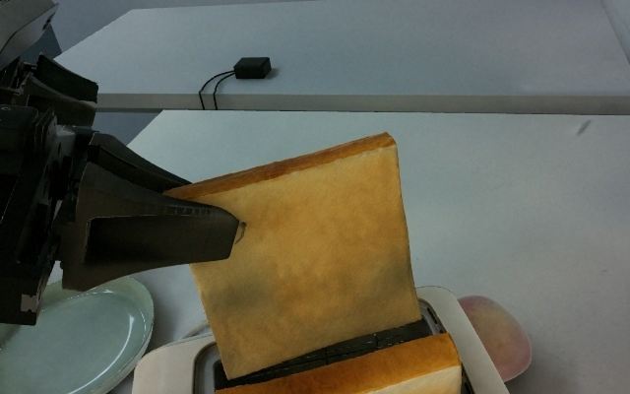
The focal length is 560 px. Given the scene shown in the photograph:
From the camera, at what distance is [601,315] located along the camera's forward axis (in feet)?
1.745

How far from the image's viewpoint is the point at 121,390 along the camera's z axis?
529 millimetres

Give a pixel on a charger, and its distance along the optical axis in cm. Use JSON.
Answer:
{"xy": [254, 67], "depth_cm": 104.3}

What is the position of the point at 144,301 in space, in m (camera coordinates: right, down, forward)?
(-0.187, 0.115, 0.613)

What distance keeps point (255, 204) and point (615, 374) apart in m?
0.388

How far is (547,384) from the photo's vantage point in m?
0.479

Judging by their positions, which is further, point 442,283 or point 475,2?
point 475,2

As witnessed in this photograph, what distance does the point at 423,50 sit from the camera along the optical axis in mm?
1074

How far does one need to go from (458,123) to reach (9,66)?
611 millimetres

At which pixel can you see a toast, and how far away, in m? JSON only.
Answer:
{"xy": [338, 226], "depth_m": 0.276}

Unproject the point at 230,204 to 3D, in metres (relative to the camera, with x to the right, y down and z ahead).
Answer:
(-0.039, 0.003, 0.260)

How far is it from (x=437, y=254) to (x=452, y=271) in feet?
0.102

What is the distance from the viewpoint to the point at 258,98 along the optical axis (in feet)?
3.312

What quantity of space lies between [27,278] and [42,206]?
0.147ft

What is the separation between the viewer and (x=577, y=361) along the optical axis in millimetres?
495

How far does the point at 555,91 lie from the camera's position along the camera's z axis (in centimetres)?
87.3

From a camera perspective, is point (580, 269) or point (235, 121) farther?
point (235, 121)

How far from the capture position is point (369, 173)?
0.267 metres

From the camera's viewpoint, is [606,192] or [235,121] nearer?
[606,192]
